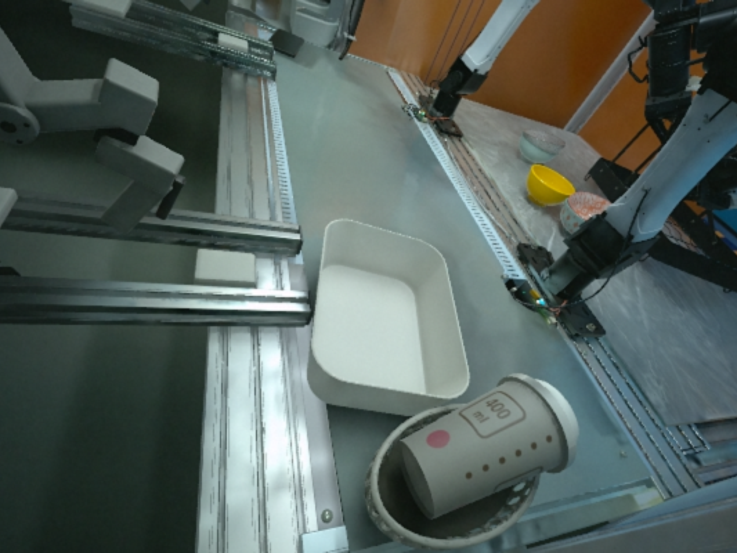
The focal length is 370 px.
Prompt: Which is nearer in depth, the lidded cup at (473,437) or the yellow bowl at (544,190)? Return JSON.
Response: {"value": "lidded cup"}

Prompt: Compare the depth of the pale plastic tub at (371,296) and the black dish rack at (723,270); which is closer to the camera? Return JSON.
Response: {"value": "pale plastic tub"}

Prompt: Work out how far the black dish rack at (723,270) is from the yellow bowl at (544,190). (Unit: cm) Return JSON.
Response: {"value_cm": 46}

Prompt: Tell which is farther away: point (567,326) or point (611,126). Return JSON.
Response: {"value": "point (611,126)"}

